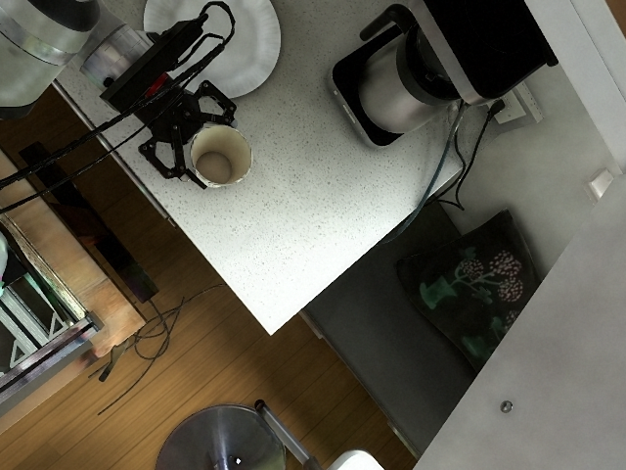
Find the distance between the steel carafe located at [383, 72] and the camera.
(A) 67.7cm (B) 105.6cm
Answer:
A
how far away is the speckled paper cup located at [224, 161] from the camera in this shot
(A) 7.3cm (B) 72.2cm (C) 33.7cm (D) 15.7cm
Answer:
B
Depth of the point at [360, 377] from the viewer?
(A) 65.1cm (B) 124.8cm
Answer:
B
